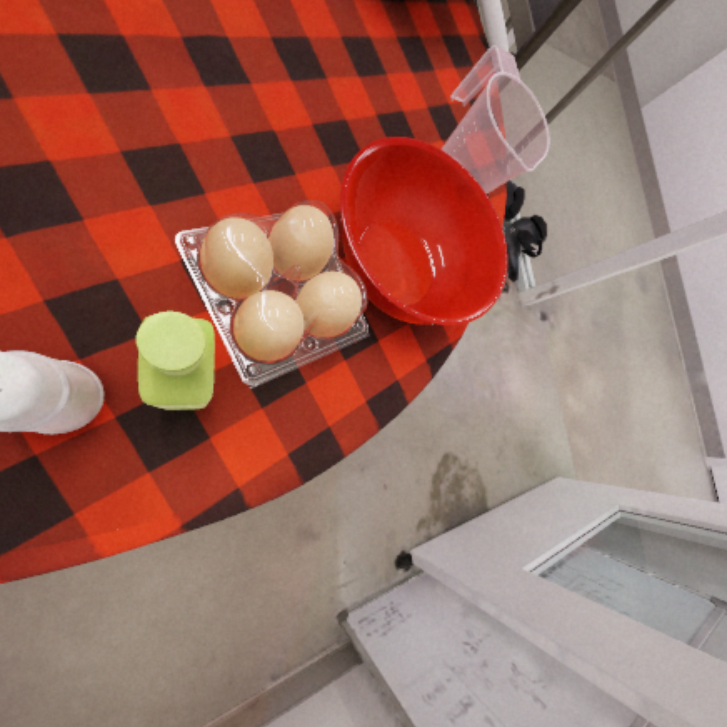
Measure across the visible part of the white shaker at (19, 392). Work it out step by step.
Actual size ≈ 3.7 cm
Edge pixels: (18, 431), (21, 350)
Size in pixels = √((21 − 18)² + (431 − 350)²) = 81 px
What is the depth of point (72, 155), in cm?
20.0
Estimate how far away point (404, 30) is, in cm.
35.2
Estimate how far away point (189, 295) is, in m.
0.220
